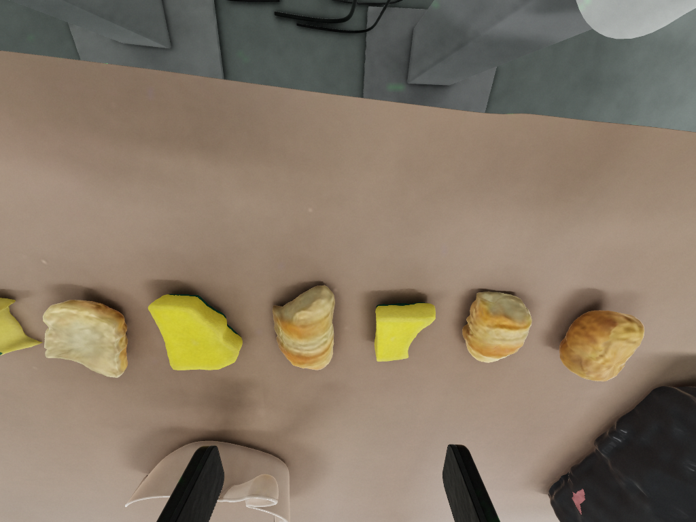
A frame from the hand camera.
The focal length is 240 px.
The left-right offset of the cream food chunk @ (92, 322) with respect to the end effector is 218 mm left.
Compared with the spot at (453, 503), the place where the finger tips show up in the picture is higher.
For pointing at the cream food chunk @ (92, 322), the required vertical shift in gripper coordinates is down.
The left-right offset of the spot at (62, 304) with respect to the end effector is 235 mm left.
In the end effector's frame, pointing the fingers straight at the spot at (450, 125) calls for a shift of 76 mm right and 134 mm up.
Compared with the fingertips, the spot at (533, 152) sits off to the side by 140 mm right.
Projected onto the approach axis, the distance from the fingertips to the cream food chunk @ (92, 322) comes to 108 mm.
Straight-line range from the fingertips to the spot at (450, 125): 192 mm.
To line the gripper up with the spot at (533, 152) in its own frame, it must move 117 mm up.
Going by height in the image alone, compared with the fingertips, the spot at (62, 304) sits higher.
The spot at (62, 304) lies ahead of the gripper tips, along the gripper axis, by 107 mm.
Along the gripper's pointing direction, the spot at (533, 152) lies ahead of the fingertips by 118 mm.
